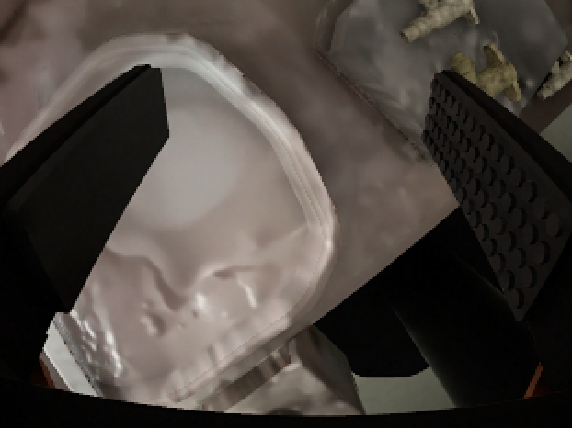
**Question:** how far apart the spot at column 271, row 188 and the yellowish fitting at column 499, row 79
**Answer:** 15.0 centimeters

**Question:** What's the extra depth of the spot at column 453, row 360 beyond the yellowish fitting at column 499, row 79?
**Answer:** 23.2 centimeters

**Question:** In three-dimensional space, how far apart are the spot at column 335, row 401 and the spot at column 186, row 105?
**Answer:** 24.9 centimeters

**Question:** Looking at this photo, what's the depth of the spot at column 195, row 98?
**Answer:** 20.0 centimeters

**Question:** what is distance between the spot at column 453, row 360 and the spot at column 195, row 98
**Answer:** 42.2 centimeters

**Question:** checking depth order, the spot at column 271, row 188 or the spot at column 335, row 401 nearer the camera?
**Answer:** the spot at column 271, row 188

